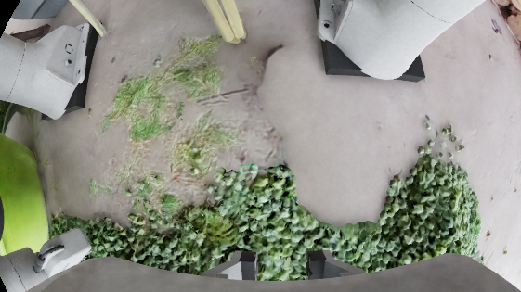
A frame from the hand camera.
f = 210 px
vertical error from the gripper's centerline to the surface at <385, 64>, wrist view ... 19.1cm up.
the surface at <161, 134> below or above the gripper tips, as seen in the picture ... Above.
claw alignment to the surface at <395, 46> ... 13.7cm right, 19.8cm up.
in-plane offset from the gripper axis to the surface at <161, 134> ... 17.5cm left, 10.1cm up.
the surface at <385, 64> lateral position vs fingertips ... 14.3cm right.
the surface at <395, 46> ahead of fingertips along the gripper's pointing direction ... 6.5cm.
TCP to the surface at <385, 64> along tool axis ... 10.3cm.
